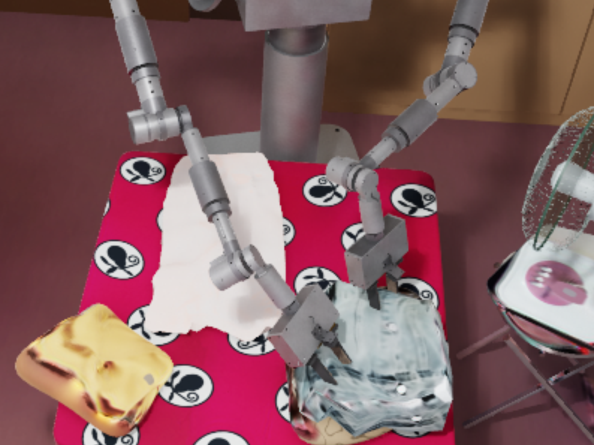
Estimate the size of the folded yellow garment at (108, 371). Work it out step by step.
Physical size ≈ 27.4 cm
Edge pixels: (46, 331), (152, 400)
Size in the image = √((152 - 46)² + (400 - 331)²) = 126 px
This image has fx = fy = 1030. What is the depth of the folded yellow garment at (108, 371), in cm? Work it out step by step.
Depth = focal length · physical size / size in the image = 1030 · 27.4 / 126 = 224.0 cm
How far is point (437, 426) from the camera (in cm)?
205.3
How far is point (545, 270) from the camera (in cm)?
247.8
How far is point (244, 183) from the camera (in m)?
2.556
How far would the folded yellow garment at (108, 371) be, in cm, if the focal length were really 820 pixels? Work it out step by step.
Depth = focal length · physical size / size in the image = 820 · 27.4 / 126 = 178.3 cm
